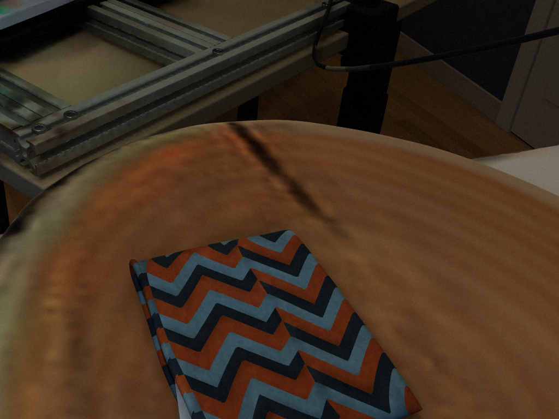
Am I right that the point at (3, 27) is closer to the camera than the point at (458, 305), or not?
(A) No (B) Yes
(A) No
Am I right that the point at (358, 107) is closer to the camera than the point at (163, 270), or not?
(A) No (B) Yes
(A) No
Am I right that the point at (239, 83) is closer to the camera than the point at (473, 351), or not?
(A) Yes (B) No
(B) No
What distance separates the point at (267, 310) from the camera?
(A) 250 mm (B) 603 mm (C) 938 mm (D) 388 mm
(A) 250 mm
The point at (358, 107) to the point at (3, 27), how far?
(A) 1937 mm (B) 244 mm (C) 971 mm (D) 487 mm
(C) 971 mm
